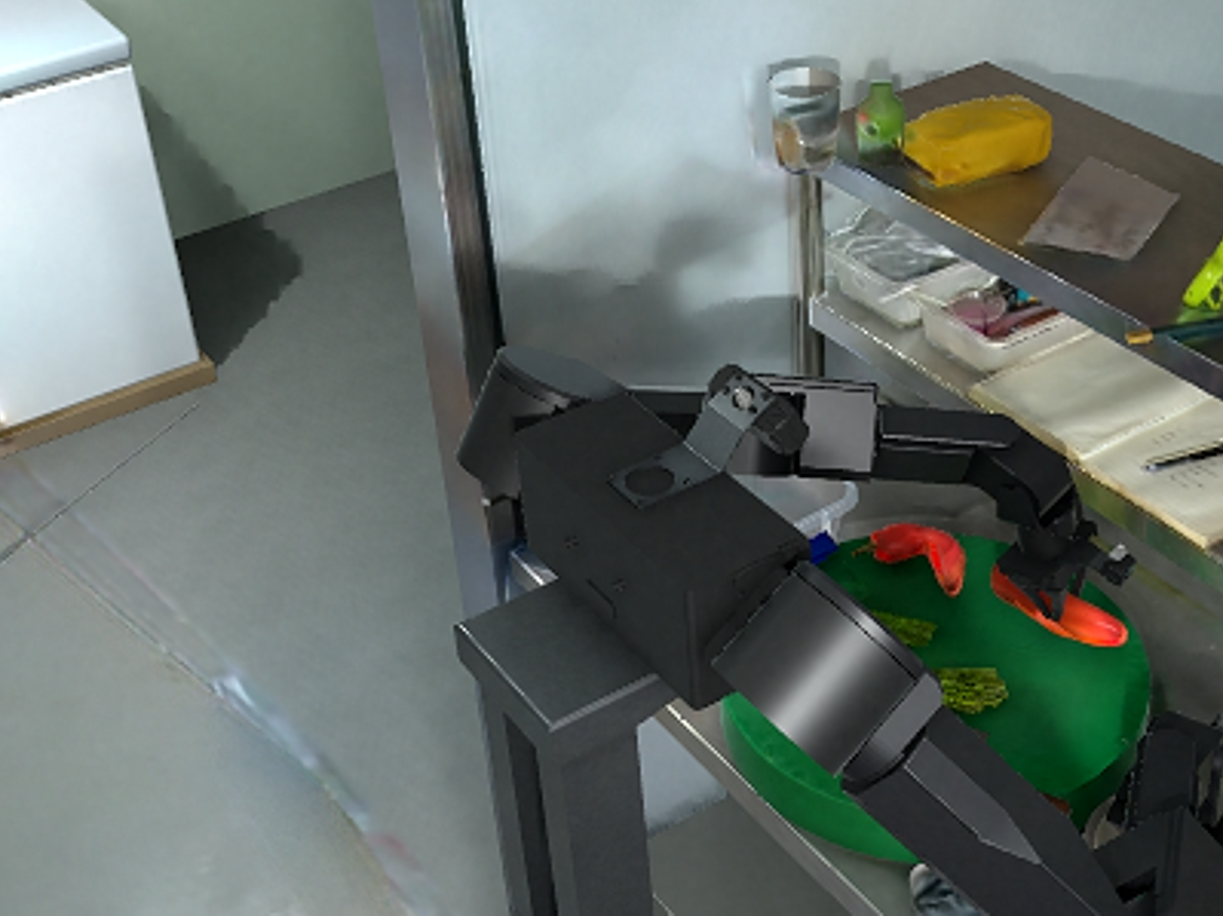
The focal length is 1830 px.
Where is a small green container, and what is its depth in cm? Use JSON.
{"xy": [878, 117], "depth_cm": 216.5}
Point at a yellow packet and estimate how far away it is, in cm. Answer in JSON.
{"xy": [957, 130], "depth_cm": 211.9}
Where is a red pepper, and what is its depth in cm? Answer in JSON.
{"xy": [1108, 632], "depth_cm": 196.9}
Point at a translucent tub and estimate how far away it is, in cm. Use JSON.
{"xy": [902, 310], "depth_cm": 231.6}
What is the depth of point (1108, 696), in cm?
195.2
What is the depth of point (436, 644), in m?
3.399
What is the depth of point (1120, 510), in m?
2.012
